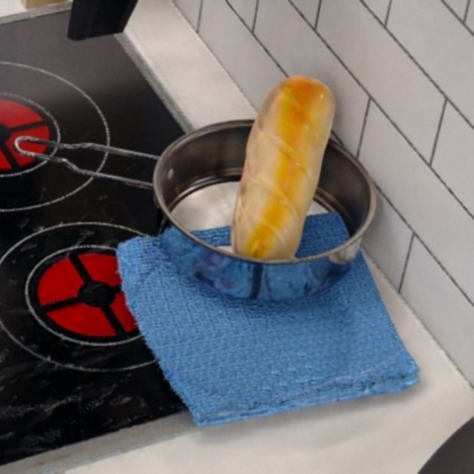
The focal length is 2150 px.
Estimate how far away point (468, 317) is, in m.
0.900
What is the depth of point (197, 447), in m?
0.872
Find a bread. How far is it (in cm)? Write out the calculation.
Position in the image: (277, 136)
Edges: (245, 159), (318, 176)
Span in the image = sqrt((318 - 245)^2 + (176 - 159)^2) = 75 px
Real span: about 3.3 cm
Depth = focal length * real span / span in the image = 2150 * 3.3 / 75 = 94.6 cm
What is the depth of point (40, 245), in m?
0.947
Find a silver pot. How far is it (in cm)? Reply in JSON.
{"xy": [218, 156], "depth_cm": 97.7}
